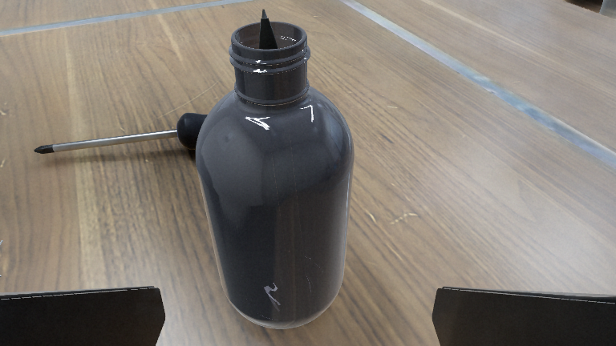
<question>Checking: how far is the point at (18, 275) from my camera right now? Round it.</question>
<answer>About 23 centimetres.</answer>
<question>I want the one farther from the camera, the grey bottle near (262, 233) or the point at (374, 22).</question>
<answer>The point at (374, 22).</answer>
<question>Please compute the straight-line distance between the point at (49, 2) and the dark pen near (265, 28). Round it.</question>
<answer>About 58 centimetres.</answer>
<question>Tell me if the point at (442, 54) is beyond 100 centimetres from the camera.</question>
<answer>No.</answer>
